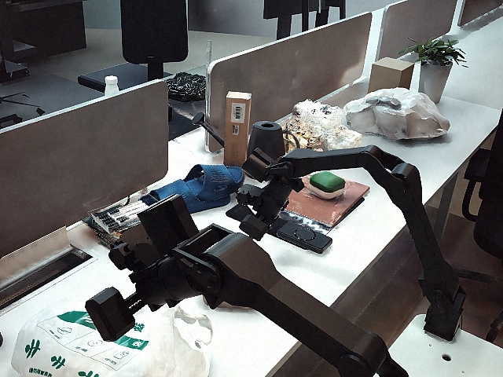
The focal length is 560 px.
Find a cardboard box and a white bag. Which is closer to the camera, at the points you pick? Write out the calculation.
Cardboard box: pixel (236, 105), depth ~ 165.8 cm
White bag: pixel (429, 124), depth ~ 215.4 cm
Comparison: 165.8 < 215.4
Closer: cardboard box
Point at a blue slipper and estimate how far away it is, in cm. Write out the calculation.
Location: (198, 181)
Opposite edges: (213, 164), (213, 200)
Apparent size = 200 - 164 = 36 px
True size ~ 10.7 cm
Depth = focal length * true size / apparent size = 560 * 10.7 / 36 = 166.4 cm
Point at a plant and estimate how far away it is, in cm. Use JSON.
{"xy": [432, 66], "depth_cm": 247.8}
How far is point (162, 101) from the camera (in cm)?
163.2
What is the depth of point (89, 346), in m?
0.990
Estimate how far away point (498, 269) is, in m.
2.752
